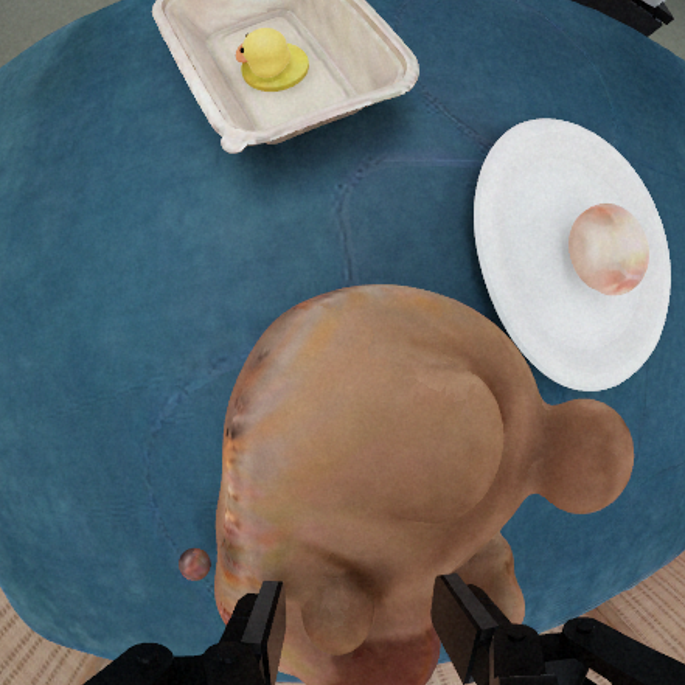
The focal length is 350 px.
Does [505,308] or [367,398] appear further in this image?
[505,308]

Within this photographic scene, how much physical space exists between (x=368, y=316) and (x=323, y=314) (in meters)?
0.017

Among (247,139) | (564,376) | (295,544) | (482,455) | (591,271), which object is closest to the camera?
(482,455)

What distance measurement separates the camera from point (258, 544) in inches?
4.61

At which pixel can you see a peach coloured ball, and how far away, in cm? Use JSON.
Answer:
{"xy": [611, 246], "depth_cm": 17.2}

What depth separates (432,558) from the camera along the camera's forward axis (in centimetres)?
11.3

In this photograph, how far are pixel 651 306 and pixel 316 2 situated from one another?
1.164ft

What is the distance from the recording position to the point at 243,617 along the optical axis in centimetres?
7.8

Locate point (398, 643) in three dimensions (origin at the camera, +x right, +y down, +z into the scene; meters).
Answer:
(0.024, 0.118, 0.103)

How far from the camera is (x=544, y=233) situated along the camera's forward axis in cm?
22.2

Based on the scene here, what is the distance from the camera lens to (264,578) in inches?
4.27

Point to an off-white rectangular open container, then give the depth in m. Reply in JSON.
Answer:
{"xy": [205, 47], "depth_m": 0.197}

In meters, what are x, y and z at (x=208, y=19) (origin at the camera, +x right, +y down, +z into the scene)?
(-0.099, -0.257, 0.183)

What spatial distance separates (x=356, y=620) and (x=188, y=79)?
269 millimetres

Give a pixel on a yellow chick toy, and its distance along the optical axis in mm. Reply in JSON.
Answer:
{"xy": [255, 48], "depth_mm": 166}

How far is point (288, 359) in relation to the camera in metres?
0.122

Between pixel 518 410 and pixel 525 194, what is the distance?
182 mm

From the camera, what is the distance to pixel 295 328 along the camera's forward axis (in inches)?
5.11

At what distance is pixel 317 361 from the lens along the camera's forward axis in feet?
0.377

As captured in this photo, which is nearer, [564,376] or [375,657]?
[375,657]
